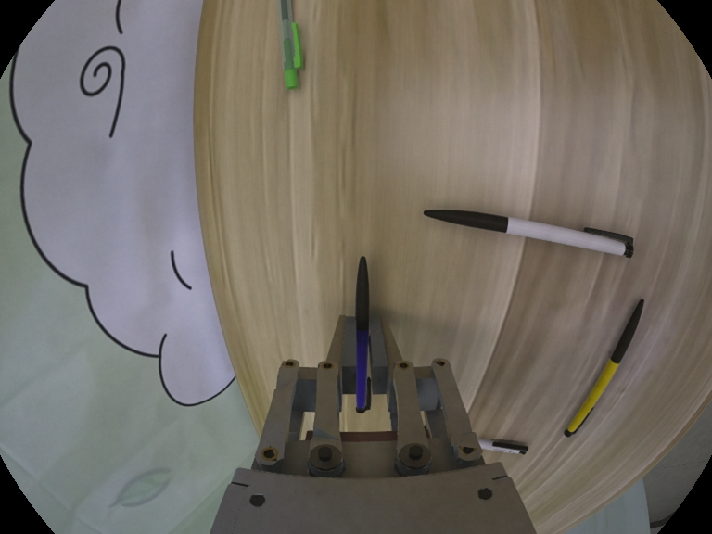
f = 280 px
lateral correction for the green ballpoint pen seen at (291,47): left
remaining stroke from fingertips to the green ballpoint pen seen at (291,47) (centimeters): 1.4
